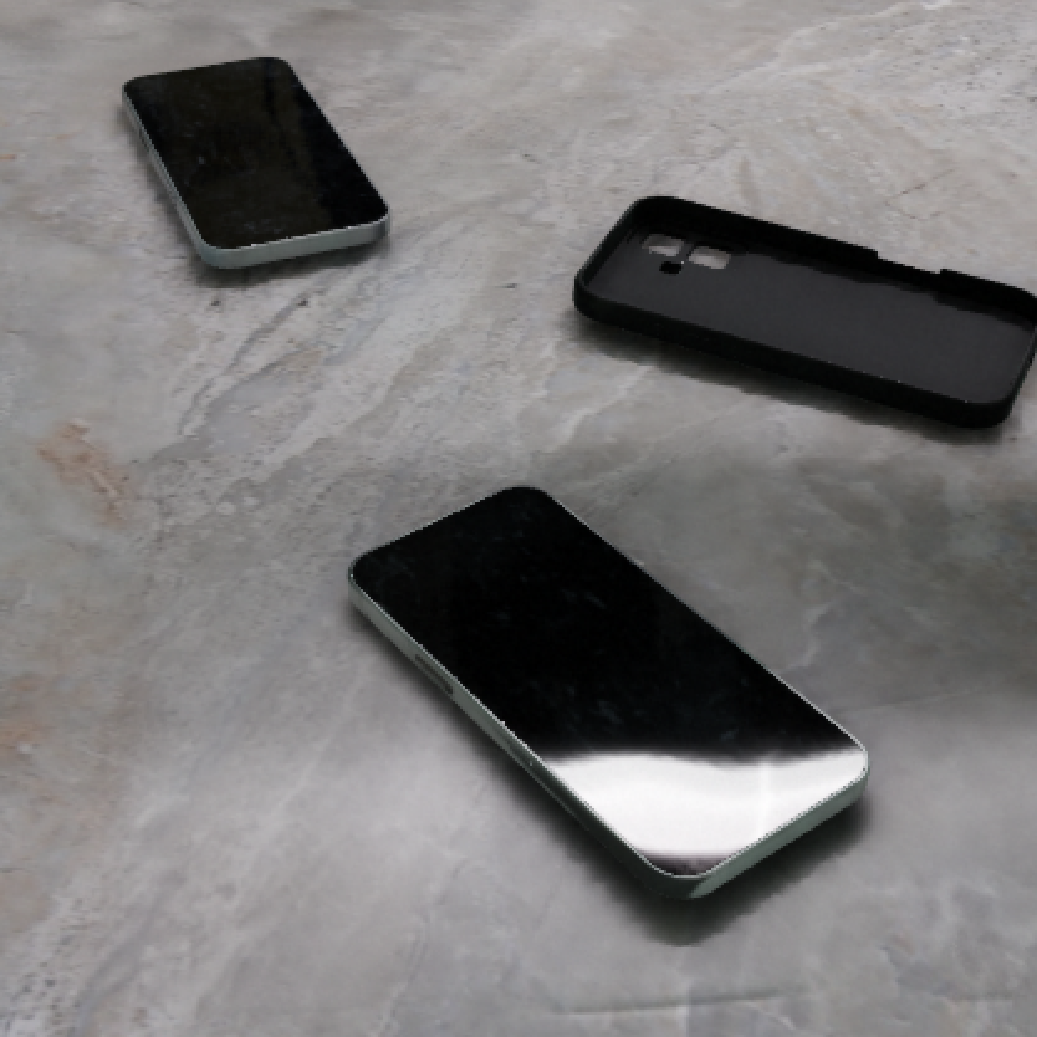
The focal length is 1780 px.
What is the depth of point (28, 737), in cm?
47.1
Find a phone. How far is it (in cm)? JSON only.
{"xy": [284, 200], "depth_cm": 64.9}
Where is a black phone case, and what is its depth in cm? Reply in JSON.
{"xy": [968, 351], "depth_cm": 59.1}
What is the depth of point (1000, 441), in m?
0.559
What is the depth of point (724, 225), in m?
0.639
